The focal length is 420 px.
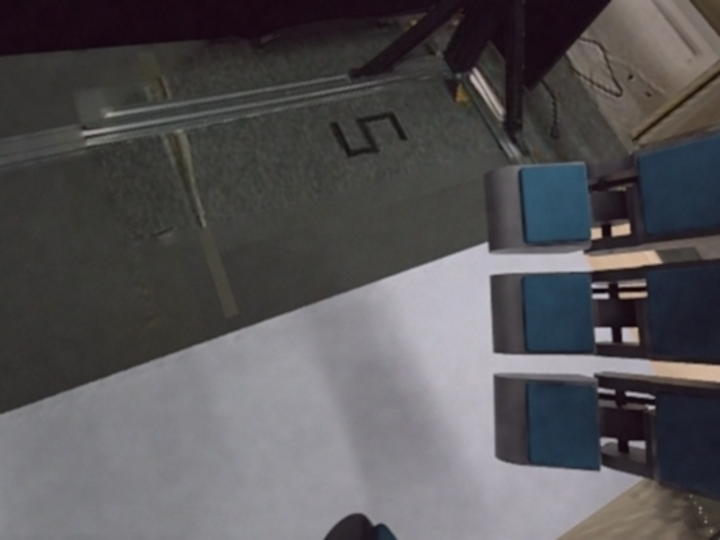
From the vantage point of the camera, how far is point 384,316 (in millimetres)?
252

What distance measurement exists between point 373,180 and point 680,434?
1.049 m

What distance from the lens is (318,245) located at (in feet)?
3.290

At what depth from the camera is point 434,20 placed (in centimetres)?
107.7

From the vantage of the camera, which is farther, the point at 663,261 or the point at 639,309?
the point at 663,261

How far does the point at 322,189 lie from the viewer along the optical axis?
106.3cm

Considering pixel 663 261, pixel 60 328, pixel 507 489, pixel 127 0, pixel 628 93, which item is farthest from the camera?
pixel 628 93

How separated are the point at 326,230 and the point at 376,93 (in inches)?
19.30

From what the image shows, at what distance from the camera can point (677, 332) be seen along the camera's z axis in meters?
0.107

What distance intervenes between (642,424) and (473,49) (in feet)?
4.368

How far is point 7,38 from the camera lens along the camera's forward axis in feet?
3.037

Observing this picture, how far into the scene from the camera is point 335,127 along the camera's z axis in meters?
1.147

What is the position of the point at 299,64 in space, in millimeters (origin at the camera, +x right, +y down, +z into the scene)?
(-177, -595, 1200)

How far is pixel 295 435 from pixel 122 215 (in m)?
0.875

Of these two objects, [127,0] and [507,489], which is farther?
[127,0]

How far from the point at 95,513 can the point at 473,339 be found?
0.214 metres

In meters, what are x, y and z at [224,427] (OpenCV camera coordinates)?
(-0.068, 0.079, 0.208)

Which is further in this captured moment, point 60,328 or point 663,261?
point 663,261

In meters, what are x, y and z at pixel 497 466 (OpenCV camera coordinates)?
(0.077, 0.111, 0.236)

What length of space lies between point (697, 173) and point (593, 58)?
1.838 meters

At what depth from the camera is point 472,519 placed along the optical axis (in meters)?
0.222

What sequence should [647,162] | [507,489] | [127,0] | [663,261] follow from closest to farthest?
[647,162]
[507,489]
[127,0]
[663,261]

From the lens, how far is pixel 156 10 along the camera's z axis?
0.996m
